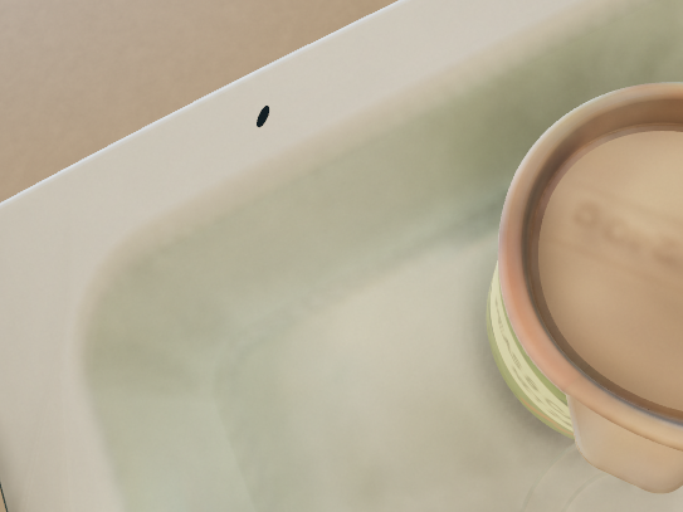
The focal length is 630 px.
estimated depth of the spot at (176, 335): 14.9cm.
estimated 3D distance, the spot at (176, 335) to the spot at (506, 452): 8.5cm.
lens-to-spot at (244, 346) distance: 17.4cm.
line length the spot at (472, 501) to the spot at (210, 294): 8.1cm.
